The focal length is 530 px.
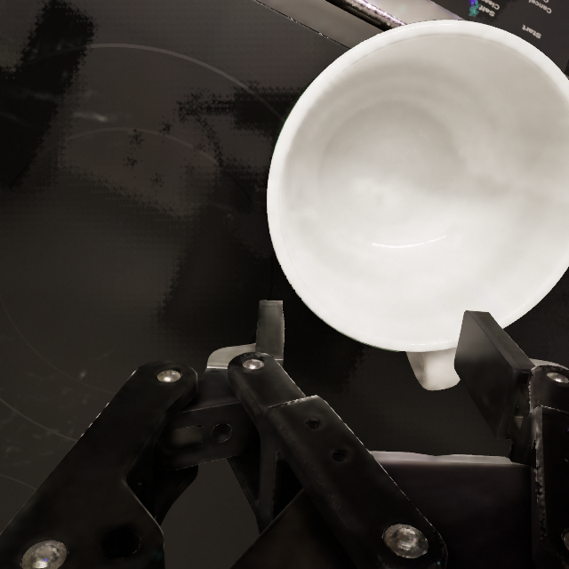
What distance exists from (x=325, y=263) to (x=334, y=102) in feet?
0.25

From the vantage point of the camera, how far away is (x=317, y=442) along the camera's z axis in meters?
0.09

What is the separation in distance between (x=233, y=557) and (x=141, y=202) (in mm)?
243

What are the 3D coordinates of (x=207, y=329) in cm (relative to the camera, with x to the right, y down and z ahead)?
(-4.4, 2.6, 30.4)

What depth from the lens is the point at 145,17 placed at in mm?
254

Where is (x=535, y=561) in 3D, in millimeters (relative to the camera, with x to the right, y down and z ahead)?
(36, 40, 76)

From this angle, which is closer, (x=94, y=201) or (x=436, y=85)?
(x=436, y=85)

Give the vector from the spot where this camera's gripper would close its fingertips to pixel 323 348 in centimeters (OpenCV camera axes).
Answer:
(-0.5, 2.3, 13.6)

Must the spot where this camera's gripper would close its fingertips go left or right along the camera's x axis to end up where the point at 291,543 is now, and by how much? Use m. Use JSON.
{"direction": "left", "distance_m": 0.026}

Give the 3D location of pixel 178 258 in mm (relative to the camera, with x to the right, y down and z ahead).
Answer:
(-58, -14, 291)

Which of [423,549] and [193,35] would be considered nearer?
[423,549]

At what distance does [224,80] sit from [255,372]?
0.19 m

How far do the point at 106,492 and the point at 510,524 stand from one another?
2.53 inches

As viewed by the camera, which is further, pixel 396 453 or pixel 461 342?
pixel 461 342

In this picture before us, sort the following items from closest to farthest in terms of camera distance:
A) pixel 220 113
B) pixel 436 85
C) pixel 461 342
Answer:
pixel 461 342, pixel 436 85, pixel 220 113

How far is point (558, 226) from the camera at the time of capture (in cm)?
20.8

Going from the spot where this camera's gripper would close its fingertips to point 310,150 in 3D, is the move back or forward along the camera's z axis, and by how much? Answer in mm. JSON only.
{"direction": "forward", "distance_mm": 86}

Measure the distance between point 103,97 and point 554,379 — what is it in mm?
239

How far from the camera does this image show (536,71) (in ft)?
0.60

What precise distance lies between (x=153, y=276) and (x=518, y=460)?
0.22 metres

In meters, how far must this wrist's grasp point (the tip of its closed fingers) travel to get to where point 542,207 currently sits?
0.10

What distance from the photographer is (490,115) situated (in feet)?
0.80

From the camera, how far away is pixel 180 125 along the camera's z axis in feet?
0.89

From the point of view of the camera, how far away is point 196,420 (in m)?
0.12

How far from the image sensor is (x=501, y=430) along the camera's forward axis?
0.14 metres

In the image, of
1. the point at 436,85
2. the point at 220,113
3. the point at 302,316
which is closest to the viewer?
the point at 436,85

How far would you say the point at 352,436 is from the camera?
93 mm
